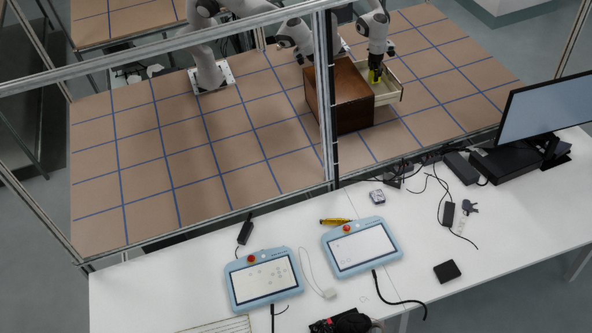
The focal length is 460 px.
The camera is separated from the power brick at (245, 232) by 2.0 meters.
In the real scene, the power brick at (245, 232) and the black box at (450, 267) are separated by 0.9 meters, point to point.
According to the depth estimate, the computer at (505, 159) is 2.1 meters from the camera.
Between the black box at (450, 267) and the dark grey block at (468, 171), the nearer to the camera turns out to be the black box.
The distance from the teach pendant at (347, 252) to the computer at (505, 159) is 0.9 meters.
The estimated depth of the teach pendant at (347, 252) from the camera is 1.9 meters.
